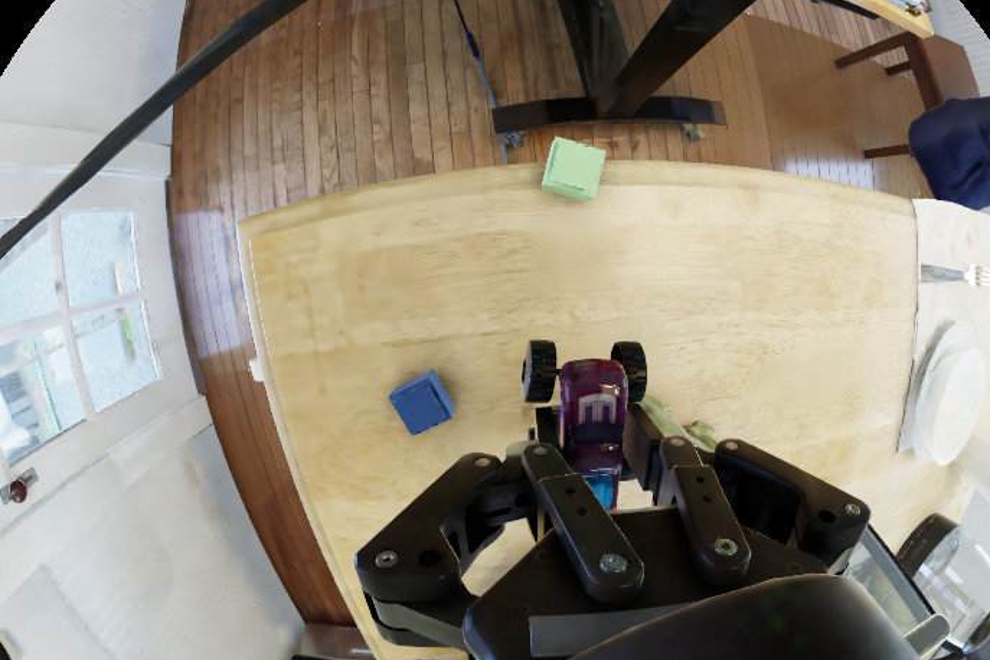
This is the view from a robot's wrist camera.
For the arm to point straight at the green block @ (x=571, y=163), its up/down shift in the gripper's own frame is 12.6 cm up.
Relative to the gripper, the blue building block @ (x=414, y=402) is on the left.
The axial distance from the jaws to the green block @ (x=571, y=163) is 8.2 cm.
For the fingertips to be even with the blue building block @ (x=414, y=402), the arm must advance 8.0 cm.
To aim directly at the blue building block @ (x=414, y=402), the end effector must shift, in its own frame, down.
